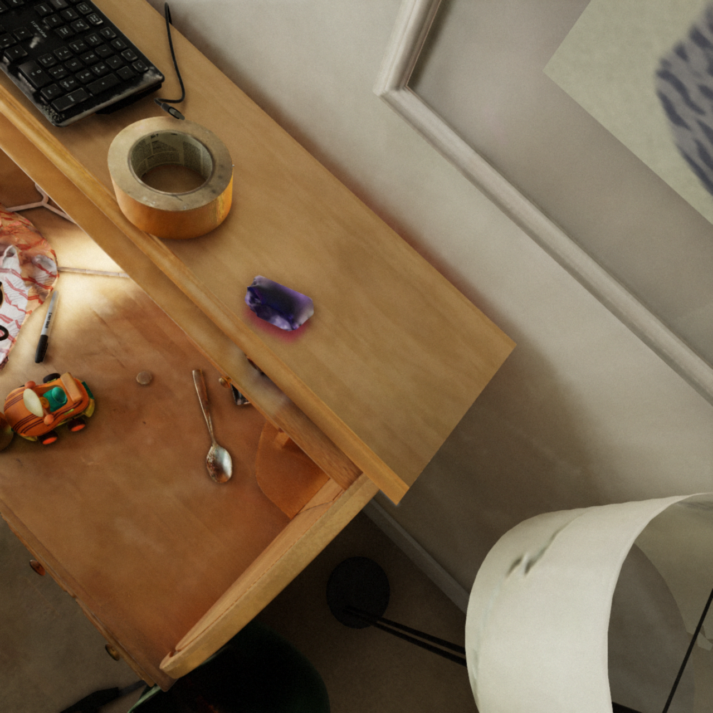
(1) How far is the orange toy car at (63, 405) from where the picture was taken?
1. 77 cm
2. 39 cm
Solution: 1
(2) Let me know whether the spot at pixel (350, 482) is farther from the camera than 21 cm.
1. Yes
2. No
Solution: 1
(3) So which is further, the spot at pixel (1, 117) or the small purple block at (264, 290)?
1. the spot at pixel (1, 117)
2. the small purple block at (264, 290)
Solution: 1
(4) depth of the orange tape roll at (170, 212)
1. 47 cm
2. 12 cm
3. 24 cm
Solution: 1
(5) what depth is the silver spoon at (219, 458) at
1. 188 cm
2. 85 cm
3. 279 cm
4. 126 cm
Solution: 2
